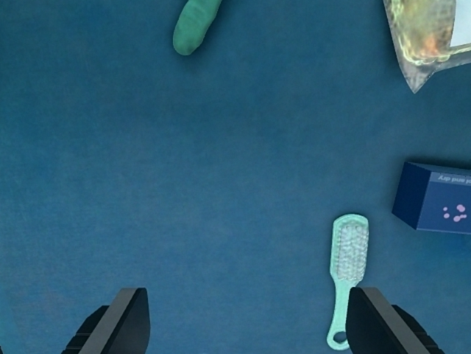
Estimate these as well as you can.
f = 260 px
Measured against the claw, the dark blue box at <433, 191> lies right.
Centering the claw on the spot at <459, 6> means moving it 135 millimeters to the right and 127 millimeters up.
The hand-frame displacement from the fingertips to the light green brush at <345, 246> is 103 millimeters to the right, 64 millimeters down and 157 millimeters forward.
